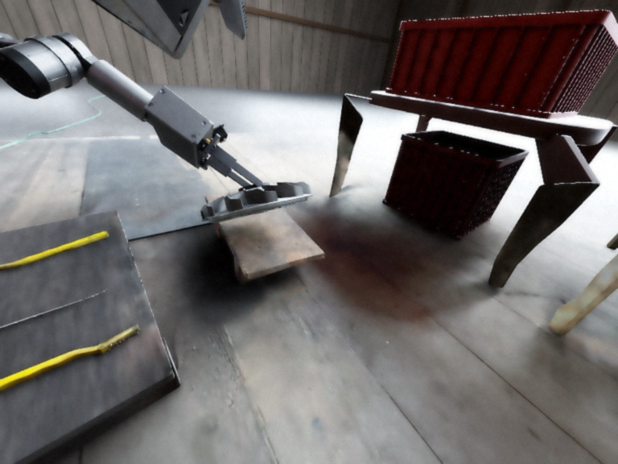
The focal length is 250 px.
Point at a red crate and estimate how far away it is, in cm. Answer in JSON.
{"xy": [520, 83], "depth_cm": 52.5}
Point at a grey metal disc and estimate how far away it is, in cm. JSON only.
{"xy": [257, 201], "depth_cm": 38.3}
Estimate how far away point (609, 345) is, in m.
0.489
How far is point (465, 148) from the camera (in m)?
0.907
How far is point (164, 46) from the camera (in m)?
0.070
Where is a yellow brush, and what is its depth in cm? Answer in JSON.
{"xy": [74, 244], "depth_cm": 44.3}
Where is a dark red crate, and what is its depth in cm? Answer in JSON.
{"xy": [464, 187], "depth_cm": 70.5}
